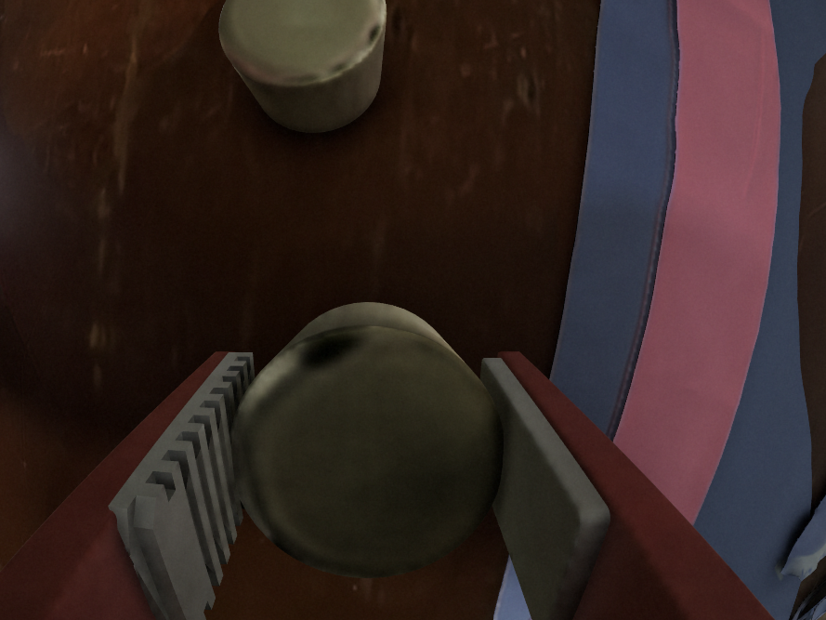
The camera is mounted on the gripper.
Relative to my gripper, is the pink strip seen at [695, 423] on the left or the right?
right
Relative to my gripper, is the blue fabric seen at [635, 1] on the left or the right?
right
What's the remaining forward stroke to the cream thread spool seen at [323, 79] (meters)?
approx. 0.027 meters
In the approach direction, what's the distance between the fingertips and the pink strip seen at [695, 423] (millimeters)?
approx. 51 millimeters
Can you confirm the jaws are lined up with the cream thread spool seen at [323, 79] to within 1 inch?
no
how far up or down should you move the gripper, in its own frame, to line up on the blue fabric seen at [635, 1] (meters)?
up: 0.111 meters
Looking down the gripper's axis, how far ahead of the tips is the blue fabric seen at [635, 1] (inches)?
approx. 2.9 inches
